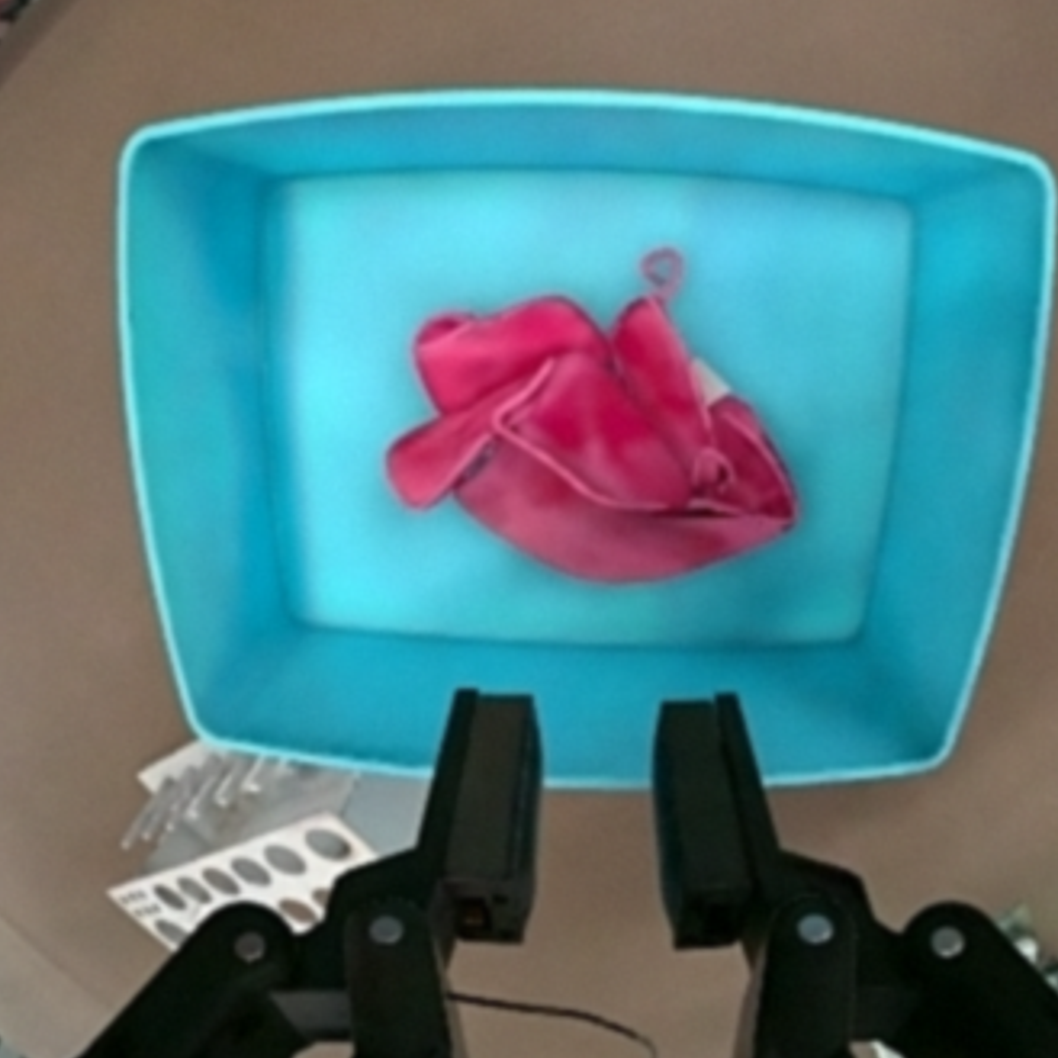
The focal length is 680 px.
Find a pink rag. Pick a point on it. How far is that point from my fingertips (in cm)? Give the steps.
Where the fingertips would meet: at (598, 733), depth ≈ 13.1 cm
Pink rag: at (606, 480), depth ≈ 27.9 cm
Ahead = object depth − fingertip depth = 27.9 − 13.1 = 14.8 cm
Right of the fingertips ≈ 0.4 cm
Down from the fingertips ≈ -4.6 cm
Distance = √(ahead² + right² + down²) = √(14.8² + 0.4² + (-4.6)²) = 15.5 cm
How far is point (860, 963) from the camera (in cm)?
6.9
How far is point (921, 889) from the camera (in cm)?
39.6
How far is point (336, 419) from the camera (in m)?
0.301
